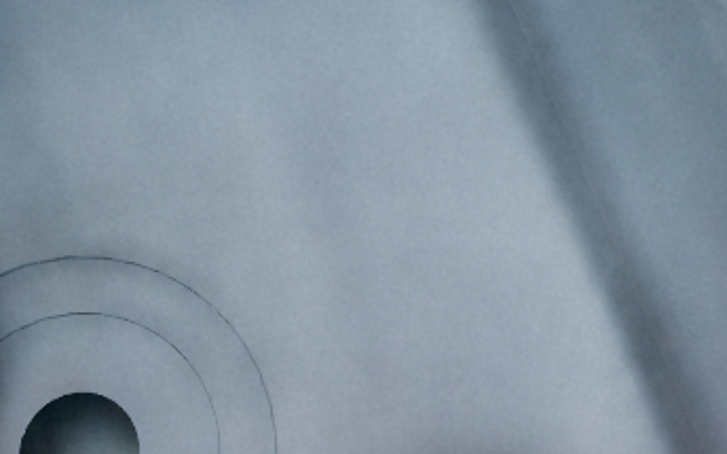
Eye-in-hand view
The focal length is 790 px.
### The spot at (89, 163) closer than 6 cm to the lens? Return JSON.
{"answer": false}

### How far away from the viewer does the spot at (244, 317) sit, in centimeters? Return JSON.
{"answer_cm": 13.1}

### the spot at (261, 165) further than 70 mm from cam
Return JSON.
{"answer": true}

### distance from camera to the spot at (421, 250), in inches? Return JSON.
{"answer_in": 5.1}

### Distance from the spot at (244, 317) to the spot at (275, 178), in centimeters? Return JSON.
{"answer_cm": 2.3}

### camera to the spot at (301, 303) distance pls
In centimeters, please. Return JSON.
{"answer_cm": 13.0}

